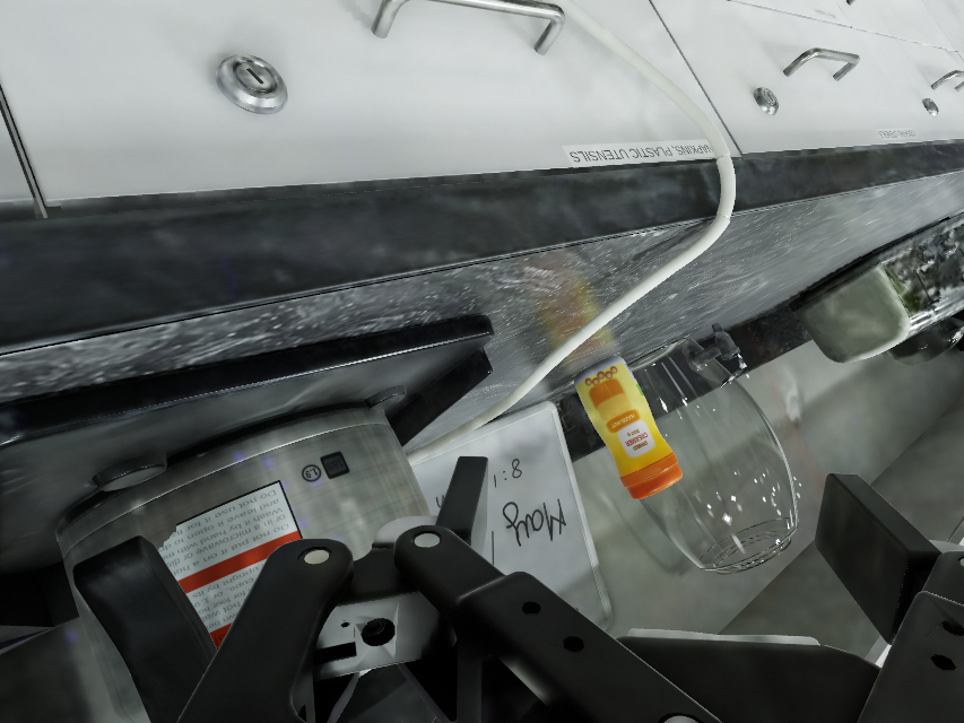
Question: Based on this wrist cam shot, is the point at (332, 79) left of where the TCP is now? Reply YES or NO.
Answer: YES.

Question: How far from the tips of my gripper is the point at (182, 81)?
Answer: It's 21.2 centimetres.

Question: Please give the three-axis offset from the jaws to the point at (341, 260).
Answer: 10.0 centimetres to the left, 5.2 centimetres up and 6.1 centimetres forward in the gripper frame.

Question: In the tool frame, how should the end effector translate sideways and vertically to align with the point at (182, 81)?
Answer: To line the gripper up with the point at (182, 81) in its own frame, it should move 15.9 centimetres to the left and 11.3 centimetres up.

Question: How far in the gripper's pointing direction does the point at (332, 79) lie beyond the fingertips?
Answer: Something like 12.5 centimetres.

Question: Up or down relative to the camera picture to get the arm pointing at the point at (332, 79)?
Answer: The gripper should go up.

